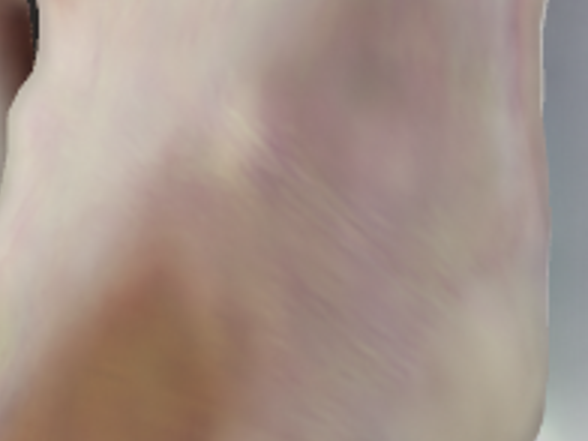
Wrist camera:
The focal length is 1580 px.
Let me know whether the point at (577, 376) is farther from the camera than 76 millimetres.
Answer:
Yes
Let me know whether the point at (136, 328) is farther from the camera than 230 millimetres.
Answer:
No
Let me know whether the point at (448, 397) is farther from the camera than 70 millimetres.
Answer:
Yes
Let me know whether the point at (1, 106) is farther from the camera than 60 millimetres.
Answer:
Yes
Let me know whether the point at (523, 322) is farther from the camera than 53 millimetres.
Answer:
Yes
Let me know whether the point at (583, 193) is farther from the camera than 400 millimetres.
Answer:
No
